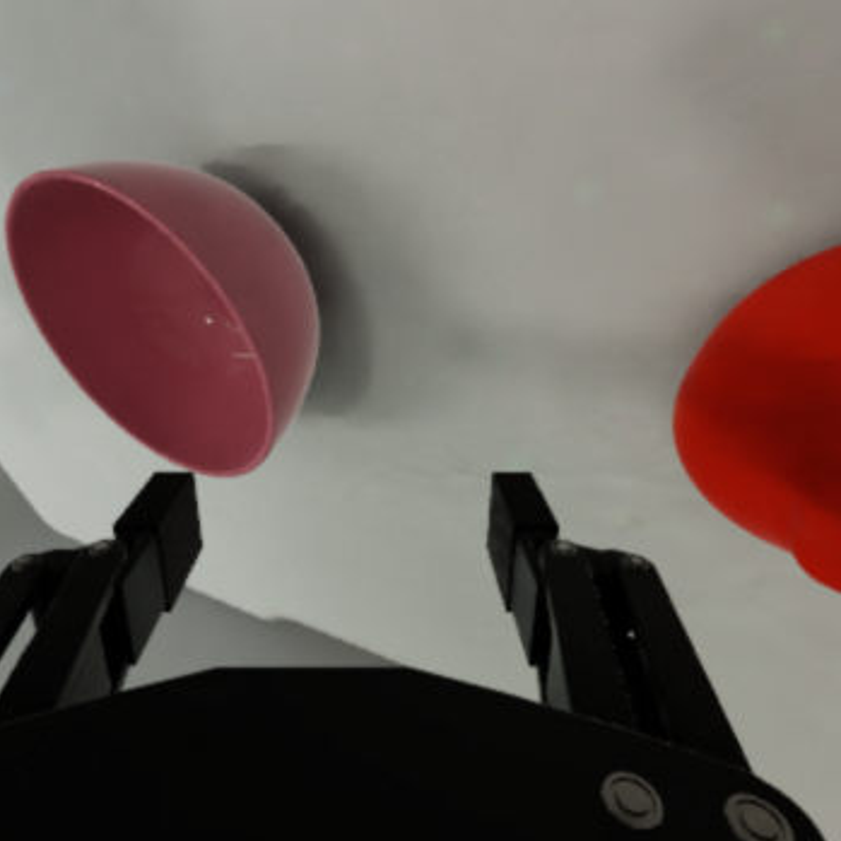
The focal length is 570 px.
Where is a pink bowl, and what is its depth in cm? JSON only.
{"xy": [150, 324], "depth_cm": 30.7}
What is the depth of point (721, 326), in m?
0.16
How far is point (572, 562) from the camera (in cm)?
8.8
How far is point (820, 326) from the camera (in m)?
0.13
